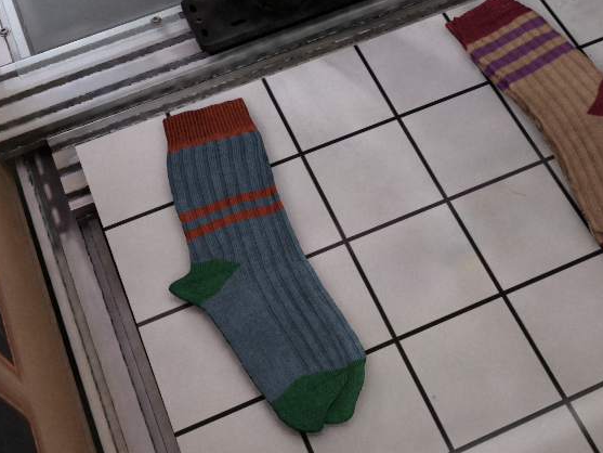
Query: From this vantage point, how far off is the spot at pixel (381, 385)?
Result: 25.7 in
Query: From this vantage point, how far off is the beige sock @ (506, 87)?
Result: 30.6 in
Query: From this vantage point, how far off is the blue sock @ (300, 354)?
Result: 25.9 in
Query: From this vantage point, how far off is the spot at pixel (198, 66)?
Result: 32.2 in
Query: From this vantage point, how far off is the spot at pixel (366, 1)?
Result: 33.4 in
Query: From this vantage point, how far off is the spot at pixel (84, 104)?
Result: 31.6 in
